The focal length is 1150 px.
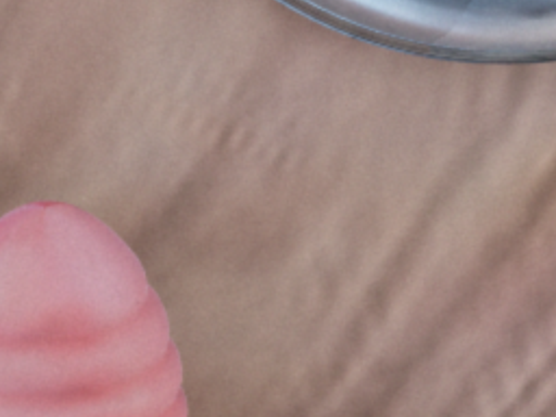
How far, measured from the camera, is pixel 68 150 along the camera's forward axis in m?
0.134

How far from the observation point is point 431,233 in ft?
0.475

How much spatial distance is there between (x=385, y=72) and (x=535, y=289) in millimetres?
39

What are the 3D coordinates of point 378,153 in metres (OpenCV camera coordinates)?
(0.012, -0.007, 0.137)

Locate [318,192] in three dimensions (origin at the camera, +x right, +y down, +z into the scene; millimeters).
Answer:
(5, -2, 140)

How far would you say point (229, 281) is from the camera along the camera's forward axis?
147mm

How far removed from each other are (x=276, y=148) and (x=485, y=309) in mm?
37

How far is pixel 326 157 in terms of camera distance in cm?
13.7

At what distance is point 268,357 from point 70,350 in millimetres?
67

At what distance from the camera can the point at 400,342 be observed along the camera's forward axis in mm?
155

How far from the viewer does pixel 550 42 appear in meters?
0.126

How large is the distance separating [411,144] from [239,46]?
0.079ft

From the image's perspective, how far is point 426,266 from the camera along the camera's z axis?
0.148 meters

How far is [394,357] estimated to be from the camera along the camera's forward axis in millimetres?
156

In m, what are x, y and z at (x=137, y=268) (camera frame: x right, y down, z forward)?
(-0.011, 0.005, 0.093)

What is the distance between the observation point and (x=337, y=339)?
0.504 ft
